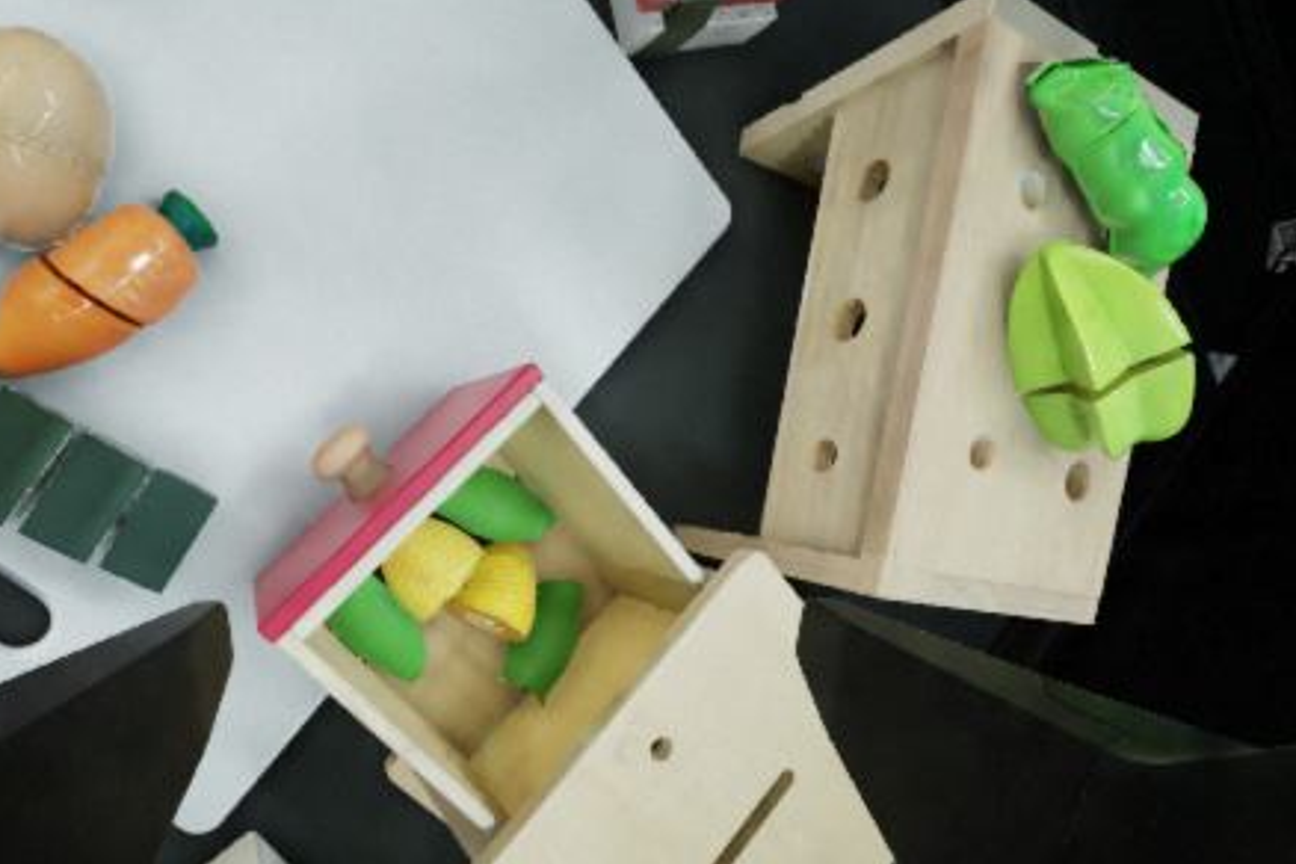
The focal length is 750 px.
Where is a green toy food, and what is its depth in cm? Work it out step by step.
Location: (1096, 297)
Edge pixels: (1097, 251), (1097, 390)
Apparent span = 390 - 251 = 139 px
True span ~ 4.4 cm
Distance = focal length * true span / apparent span = 750 * 4.4 / 139 = 23.7 cm
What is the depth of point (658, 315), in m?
0.358
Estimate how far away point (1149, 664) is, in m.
0.438
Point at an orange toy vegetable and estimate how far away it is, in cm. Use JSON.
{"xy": [128, 276], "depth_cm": 23.3}
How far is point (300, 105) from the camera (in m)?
0.277
